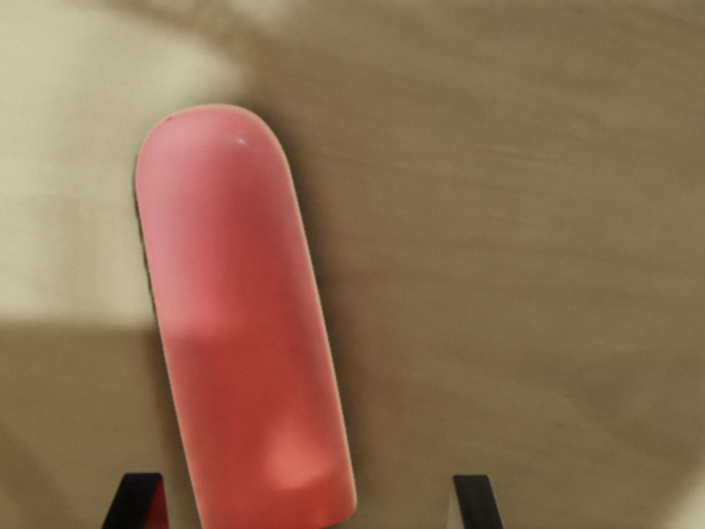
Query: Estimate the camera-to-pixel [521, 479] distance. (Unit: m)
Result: 0.207
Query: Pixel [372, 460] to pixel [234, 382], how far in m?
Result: 0.055
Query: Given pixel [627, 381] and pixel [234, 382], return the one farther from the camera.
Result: pixel [627, 381]
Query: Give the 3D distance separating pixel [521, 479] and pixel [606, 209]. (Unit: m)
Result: 0.082
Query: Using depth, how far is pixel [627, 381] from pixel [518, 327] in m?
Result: 0.035
